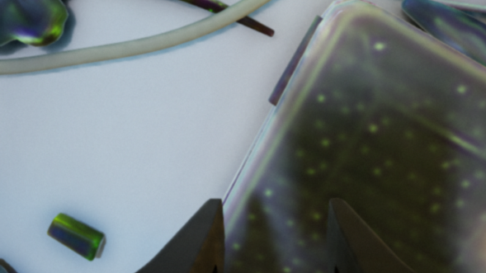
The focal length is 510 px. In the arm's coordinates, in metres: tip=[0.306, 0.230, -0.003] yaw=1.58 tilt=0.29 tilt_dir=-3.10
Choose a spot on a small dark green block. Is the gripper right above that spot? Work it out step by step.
Small dark green block: pixel (76, 233)
Going straight down, the gripper lands at: (276, 163)
Offset right in the picture ~ -0.073 m
Offset up in the picture ~ -0.034 m
Picture right, in the arm's axes = (cos(yaw), sin(yaw)) = (cos(1.58), sin(1.58)) = (-0.009, 1.000)
Picture up, in the arm's axes = (-sin(yaw), cos(yaw)) = (-1.000, -0.009)
Move = offset right * picture right + offset up * picture up = -0.073 * (-0.009, 1.000) + (-0.034) * (-1.000, -0.009) = (0.035, -0.073) m
Target = tip + move = (0.306, 0.230) + (0.035, -0.073) = (0.341, 0.157) m
Distance to move = sqrt(0.035**2 + (-0.073)**2) = 0.081 m
Lined up (within 0.02 m)? 0.081 >= 0.02, so no
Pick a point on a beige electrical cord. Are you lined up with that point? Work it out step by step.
Beige electrical cord: pixel (12, 68)
Going straight down, the gripper lands at: (276, 163)
Offset right in the picture ~ -0.090 m
Offset up in the picture ~ 0.026 m
Picture right, in the arm's axes = (cos(yaw), sin(yaw)) = (cos(1.58), sin(1.58)) = (-0.009, 1.000)
Picture up, in the arm's axes = (-sin(yaw), cos(yaw)) = (-1.000, -0.009)
Move = offset right * picture right + offset up * picture up = -0.090 * (-0.009, 1.000) + 0.026 * (-1.000, -0.009) = (-0.025, -0.090) m
Target = tip + move = (0.306, 0.230) + (-0.025, -0.090) = (0.281, 0.140) m
Distance to move = sqrt((-0.025)**2 + (-0.090)**2) = 0.093 m
Lined up (within 0.02 m)? 0.093 >= 0.02, so no
